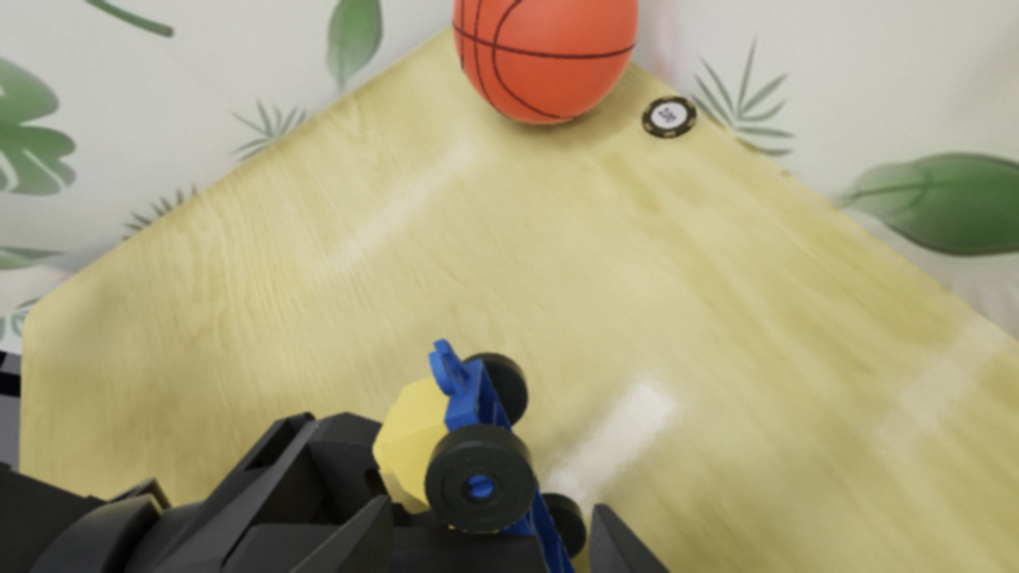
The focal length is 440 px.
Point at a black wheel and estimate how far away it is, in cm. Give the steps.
Pixel: (454, 468)
Edges: (480, 423), (480, 533)
Span in the image = 533 - 423 = 110 px
Actual span ≈ 2.8 cm
Depth = focal length × actual span / span in the image = 440 × 2.8 / 110 = 11.2 cm
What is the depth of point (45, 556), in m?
0.135
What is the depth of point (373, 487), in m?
0.163
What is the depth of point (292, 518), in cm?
13.9
